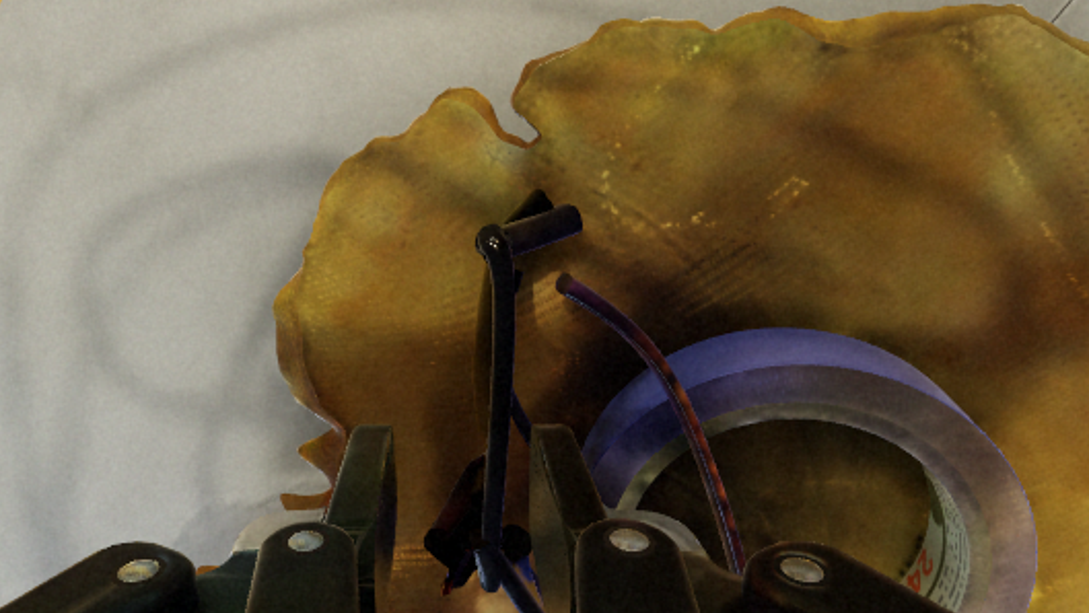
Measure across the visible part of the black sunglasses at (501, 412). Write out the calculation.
True size ≈ 7.3 cm
Edges: (489, 592), (515, 207)
Apparent size = √((515 − 489)² + (592 − 207)²) = 386 px
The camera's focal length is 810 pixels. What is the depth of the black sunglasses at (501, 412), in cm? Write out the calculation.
Distance from the camera = focal length × true size / apparent size = 810 × 7.3 / 386 = 15.3 cm
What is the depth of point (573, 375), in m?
0.197
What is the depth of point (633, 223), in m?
0.171
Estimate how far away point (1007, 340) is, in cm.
18.0
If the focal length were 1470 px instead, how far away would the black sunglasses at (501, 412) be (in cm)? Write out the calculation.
Distance from the camera = focal length × true size / apparent size = 1470 × 7.3 / 386 = 27.8 cm
